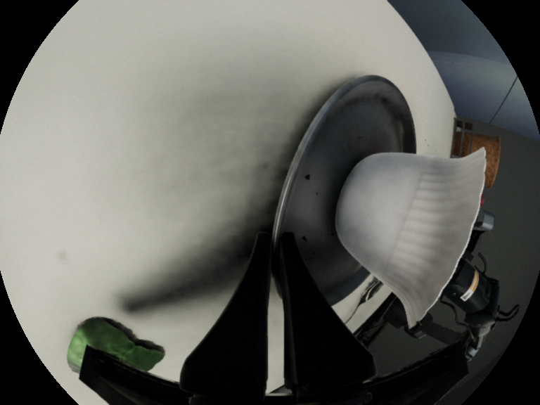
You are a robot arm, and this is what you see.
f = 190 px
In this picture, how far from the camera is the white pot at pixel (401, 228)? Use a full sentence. The white pot at pixel (401, 228) appears at a camera distance of 7.7 cm.
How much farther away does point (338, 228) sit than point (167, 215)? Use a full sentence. With point (167, 215) set to zero depth, point (338, 228) sits at 5.3 cm.
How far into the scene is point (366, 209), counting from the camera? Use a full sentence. Point (366, 209) lies at roughly 9.8 cm from the camera.
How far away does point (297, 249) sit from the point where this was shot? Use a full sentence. Relative to the camera, point (297, 249) sits at a depth of 8.0 cm.
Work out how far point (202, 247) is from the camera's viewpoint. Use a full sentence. As far as I can tell, point (202, 247) is 8.5 cm from the camera.
